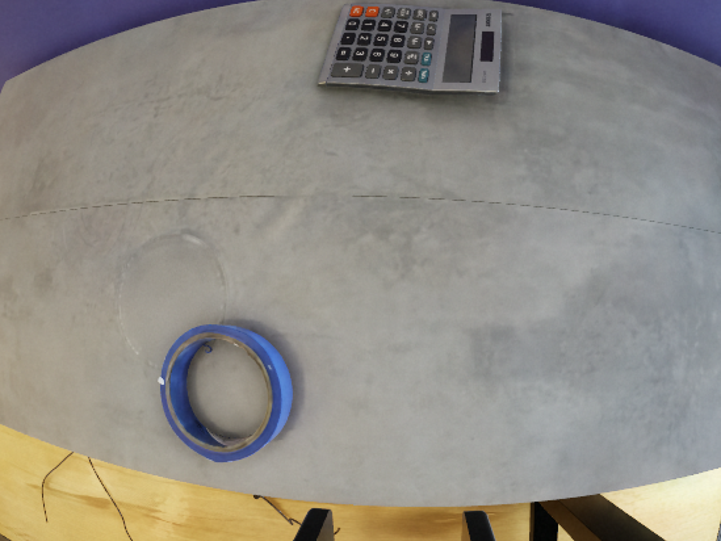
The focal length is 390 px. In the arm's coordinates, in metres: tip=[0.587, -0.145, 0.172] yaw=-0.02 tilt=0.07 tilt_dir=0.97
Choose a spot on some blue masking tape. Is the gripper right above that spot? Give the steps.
Blue masking tape: at (171, 399)
Where the gripper would land: (396, 420)
Error right in the image ≈ -0.157 m
Error up in the image ≈ 0.011 m
Image right, in the arm's axes = (cos(yaw), sin(yaw)) = (cos(-0.02), sin(-0.02)) = (1.000, -0.020)
Image up, in the arm's axes = (-sin(yaw), cos(yaw)) = (0.020, 1.000)
Move = error right × image right + error up × image up = -0.157 × (1.000, -0.020) + 0.011 × (0.020, 1.000) = (-0.157, 0.014) m
Goal = tip + move = (0.587, -0.145) + (-0.157, 0.014) = (0.430, -0.131) m
Length of the move = √((-0.157)² + 0.014²) = 0.158 m
Lined up (within 0.02 m)? 0.158 ≥ 0.02, so no
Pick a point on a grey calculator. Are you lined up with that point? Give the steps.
Grey calculator: at (371, 58)
Where the gripper would land: (396, 420)
Error right in the image ≈ -0.021 m
Error up in the image ≈ 0.274 m
Image right, in the arm's axes = (cos(yaw), sin(yaw)) = (cos(-0.02), sin(-0.02)) = (1.000, -0.020)
Image up, in the arm's axes = (-sin(yaw), cos(yaw)) = (0.020, 1.000)
Move = error right × image right + error up × image up = -0.021 × (1.000, -0.020) + 0.274 × (0.020, 1.000) = (-0.016, 0.274) m
Goal = tip + move = (0.587, -0.145) + (-0.016, 0.274) = (0.571, 0.129) m
Length of the move = √((-0.016)² + 0.274²) = 0.274 m
Lined up (within 0.02 m)? 0.274 ≥ 0.02, so no
